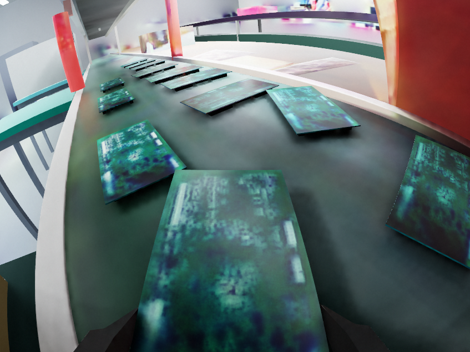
- Camera frame question: should the TCP go up or down to point at the green circuit board located at (213, 102)?
- Up
- How big is the sideways gap from the hand to the green circuit board located at (213, 102), and which way?
- 2.3cm to the left
- How far forward until the jaws are level with the green circuit board located at (213, 102)?
- Approximately 29.0cm
